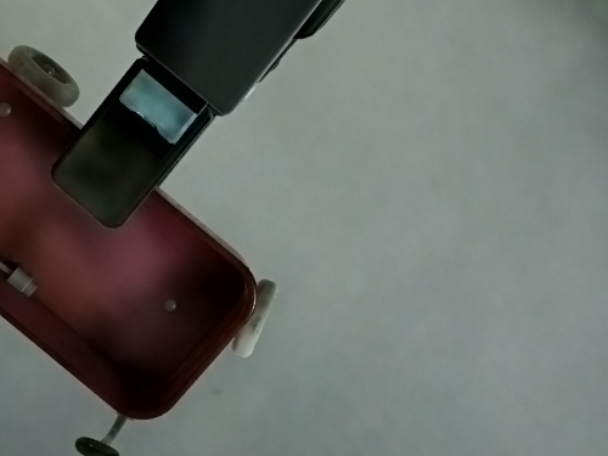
Query: is point [113, 41] further away than 110cm from cam
True or false?
Result: false
Query: For this image, determine the depth of point [476, 118]. I need it in centimetres. Roughly is fine.
Result: 54cm
Query: How far away from the viewer does point [607, 345] sit? I need it in centimetres. Roughly is fine.
Result: 50cm
Query: Estimate the camera's range to point [198, 446]. I need it in centimetres. Roughly is fine.
Result: 47cm
Query: Tell me the distance between the camera and point [404, 60]. I need it in centimetres. Roughly is fine.
Result: 55cm
Query: Which has the lower depth value, point [538, 18] or point [424, 421]?
Result: point [424, 421]
Query: If I drew a straight line from point [424, 421] to point [113, 41], how long would it be? I need it in centimetres. Roughly is fine.
Result: 17cm
